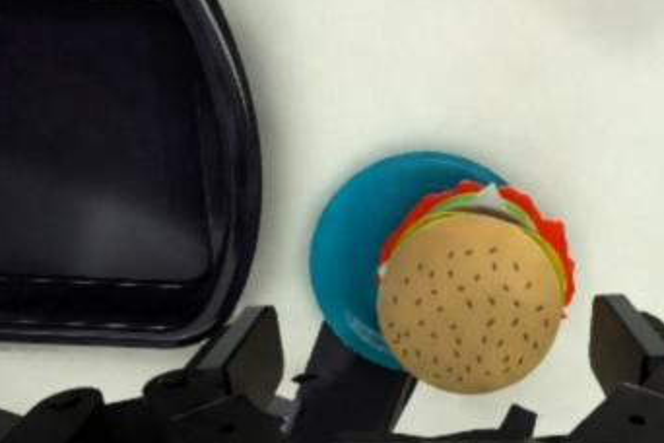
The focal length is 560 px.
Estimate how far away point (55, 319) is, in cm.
22.6
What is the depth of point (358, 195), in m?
0.23
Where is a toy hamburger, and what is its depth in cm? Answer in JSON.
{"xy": [498, 313], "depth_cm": 18.3}
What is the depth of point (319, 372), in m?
0.27
